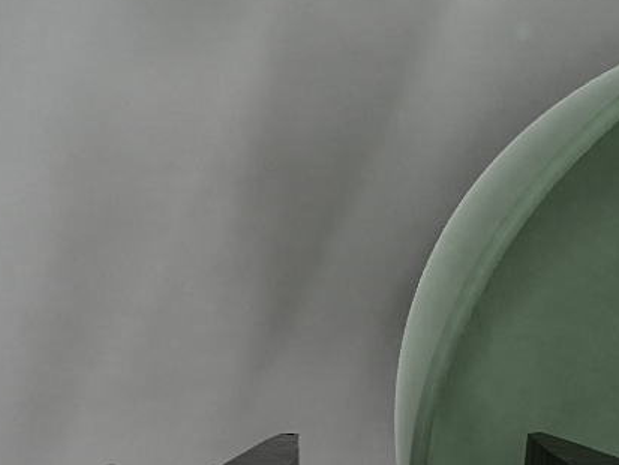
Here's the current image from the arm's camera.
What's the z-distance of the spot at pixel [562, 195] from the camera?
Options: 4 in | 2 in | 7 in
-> 7 in
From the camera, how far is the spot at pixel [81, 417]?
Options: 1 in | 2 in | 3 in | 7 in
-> 7 in
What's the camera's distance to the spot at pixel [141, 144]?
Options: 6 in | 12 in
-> 6 in
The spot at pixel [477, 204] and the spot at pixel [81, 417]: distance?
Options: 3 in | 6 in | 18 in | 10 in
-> 3 in
